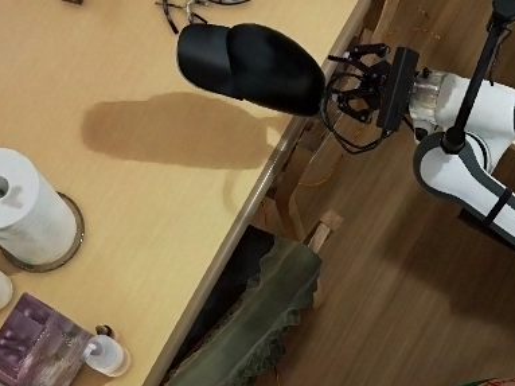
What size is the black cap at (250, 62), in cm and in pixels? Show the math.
True span: about 26.4 cm
Opposite edges: (177, 42), (325, 83)
Apparent span = sqrt((325 - 177)^2 + (83 - 42)^2) = 154 px
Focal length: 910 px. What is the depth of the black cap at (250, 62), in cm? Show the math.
Distance = focal length * true span / apparent span = 910 * 26.4 / 154 = 156.0 cm
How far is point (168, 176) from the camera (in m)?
1.81
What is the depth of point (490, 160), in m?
1.47
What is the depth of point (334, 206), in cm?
260.5
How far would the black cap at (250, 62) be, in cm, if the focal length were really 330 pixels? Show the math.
Distance = focal length * true span / apparent span = 330 * 26.4 / 154 = 56.6 cm
